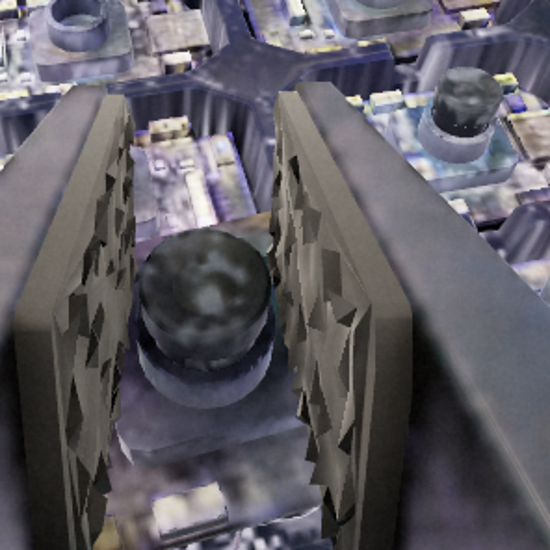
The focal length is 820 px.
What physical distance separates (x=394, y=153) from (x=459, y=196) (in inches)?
5.03

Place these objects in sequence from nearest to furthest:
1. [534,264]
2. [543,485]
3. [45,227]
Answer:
[543,485], [45,227], [534,264]

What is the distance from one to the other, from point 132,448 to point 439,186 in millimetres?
115

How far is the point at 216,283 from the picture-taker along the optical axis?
85 mm

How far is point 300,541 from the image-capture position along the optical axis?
0.136 meters

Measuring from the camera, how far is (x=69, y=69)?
0.648ft

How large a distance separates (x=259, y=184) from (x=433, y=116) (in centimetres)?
4.2

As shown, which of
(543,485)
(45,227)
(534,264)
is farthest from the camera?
(534,264)

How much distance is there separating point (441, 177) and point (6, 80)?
0.108 metres

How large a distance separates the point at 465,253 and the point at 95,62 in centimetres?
16.8

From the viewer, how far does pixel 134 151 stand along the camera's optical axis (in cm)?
18.1

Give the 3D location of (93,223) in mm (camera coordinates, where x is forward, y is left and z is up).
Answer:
(58, 13, 4)

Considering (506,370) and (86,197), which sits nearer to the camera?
(506,370)

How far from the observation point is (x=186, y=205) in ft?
0.597

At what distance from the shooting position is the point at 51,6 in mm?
196

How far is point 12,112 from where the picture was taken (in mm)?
180

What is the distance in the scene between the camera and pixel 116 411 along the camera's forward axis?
0.218ft

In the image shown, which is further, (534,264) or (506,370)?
(534,264)

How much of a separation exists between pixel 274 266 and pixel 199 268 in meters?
0.010

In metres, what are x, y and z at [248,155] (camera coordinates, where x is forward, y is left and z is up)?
(0.194, 0.006, 0.029)

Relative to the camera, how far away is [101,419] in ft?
0.198

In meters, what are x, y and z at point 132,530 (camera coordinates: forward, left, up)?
(0.093, 0.016, -0.029)
